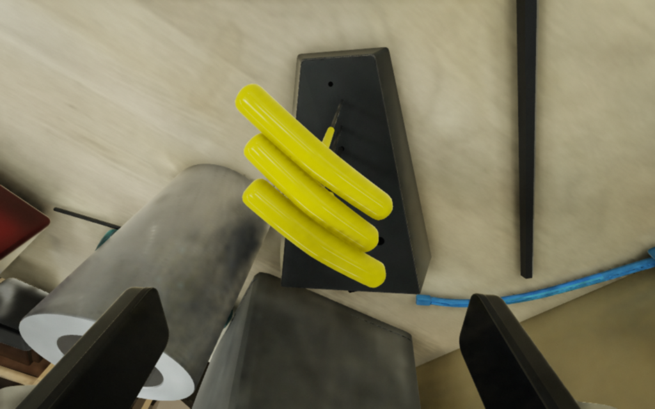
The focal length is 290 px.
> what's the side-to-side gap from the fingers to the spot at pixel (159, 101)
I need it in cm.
12.9 cm to the left
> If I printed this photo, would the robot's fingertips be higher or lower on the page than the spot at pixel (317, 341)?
higher
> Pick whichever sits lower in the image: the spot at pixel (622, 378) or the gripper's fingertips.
the spot at pixel (622, 378)
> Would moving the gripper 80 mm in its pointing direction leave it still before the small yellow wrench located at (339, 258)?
no
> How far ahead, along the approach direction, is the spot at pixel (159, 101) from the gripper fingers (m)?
0.169 m
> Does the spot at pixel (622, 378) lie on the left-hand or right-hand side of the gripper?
right
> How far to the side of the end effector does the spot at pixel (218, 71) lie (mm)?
74 mm to the left
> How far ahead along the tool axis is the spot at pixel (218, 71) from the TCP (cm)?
15.6 cm
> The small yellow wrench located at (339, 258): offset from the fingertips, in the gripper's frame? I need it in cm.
1.0 cm to the right, 1.3 cm down, 3.1 cm forward
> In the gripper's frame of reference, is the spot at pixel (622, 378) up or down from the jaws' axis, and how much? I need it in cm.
16.4 cm down
